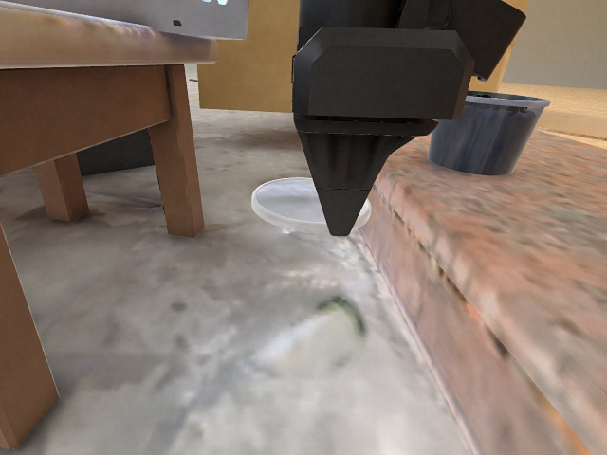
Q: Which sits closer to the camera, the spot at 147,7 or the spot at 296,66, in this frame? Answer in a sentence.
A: I'd say the spot at 296,66.
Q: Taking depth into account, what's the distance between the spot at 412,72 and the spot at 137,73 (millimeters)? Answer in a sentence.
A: My estimate is 163 millimetres.
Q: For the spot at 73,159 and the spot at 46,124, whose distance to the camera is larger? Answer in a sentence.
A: The spot at 73,159 is the farther one.
